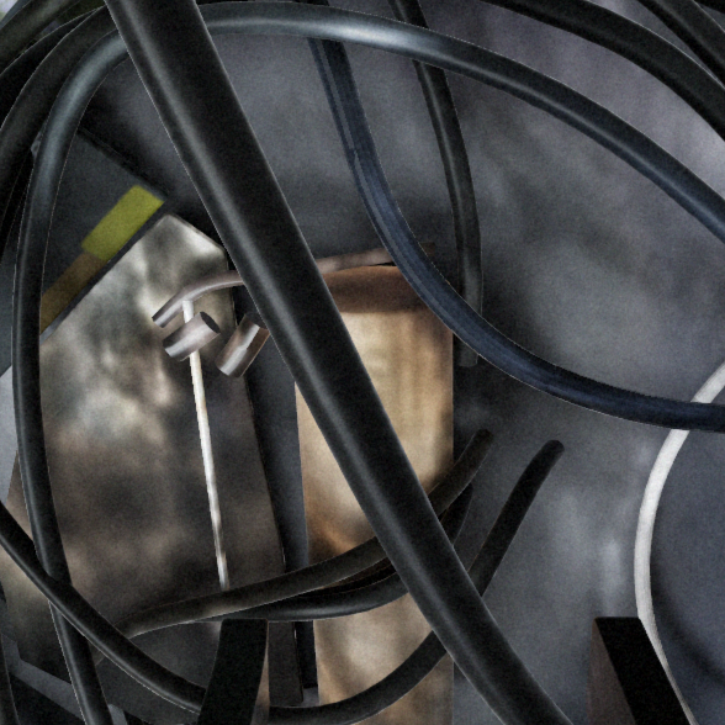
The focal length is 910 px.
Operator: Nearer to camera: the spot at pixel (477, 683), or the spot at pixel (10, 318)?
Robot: the spot at pixel (477, 683)
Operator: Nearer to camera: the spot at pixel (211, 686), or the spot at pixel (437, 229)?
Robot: the spot at pixel (211, 686)
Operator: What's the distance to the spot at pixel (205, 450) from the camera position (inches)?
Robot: 7.7 in
